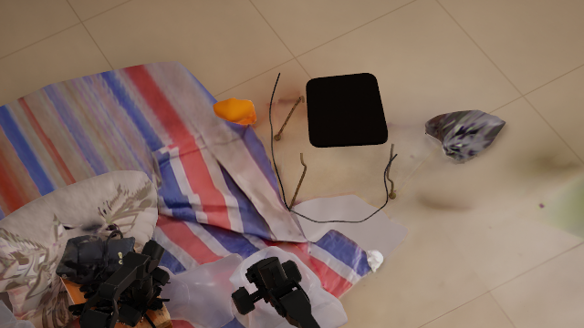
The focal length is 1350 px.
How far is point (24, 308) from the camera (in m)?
4.072
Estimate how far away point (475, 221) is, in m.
4.424
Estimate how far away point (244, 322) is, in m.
4.243
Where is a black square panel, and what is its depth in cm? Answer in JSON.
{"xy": [334, 117], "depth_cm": 435.4}
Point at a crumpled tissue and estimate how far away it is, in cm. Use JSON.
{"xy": [376, 257], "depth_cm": 433.9}
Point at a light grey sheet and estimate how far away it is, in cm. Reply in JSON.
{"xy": [368, 235], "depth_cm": 440.7}
